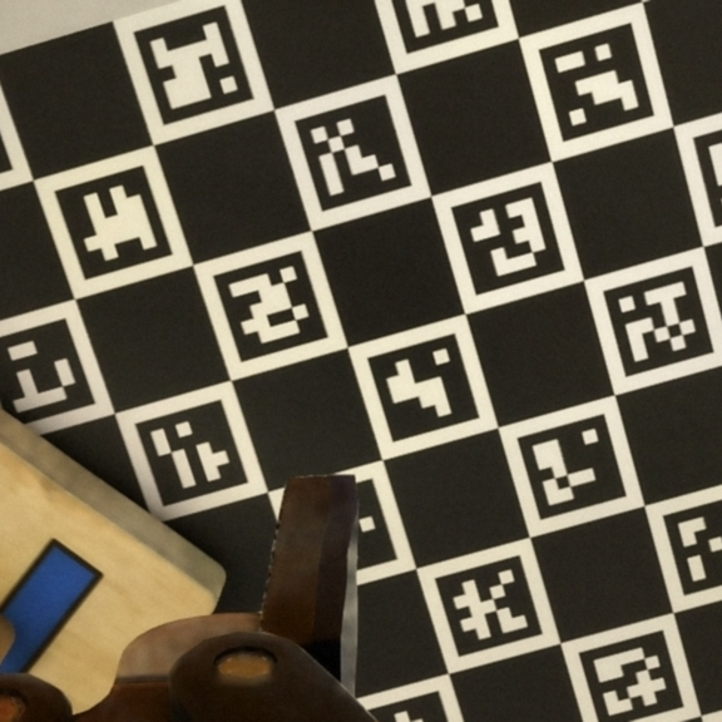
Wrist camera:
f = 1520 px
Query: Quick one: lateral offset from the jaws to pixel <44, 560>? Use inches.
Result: 3.3 in left, more or less.
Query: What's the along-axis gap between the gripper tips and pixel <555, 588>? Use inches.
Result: Pixel <555, 588>: 3.0 in.
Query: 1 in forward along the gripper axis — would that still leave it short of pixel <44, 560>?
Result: yes
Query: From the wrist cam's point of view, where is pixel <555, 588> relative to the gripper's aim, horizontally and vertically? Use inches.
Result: Move 0.0 in left and 1.9 in down to align with pixel <555, 588>.
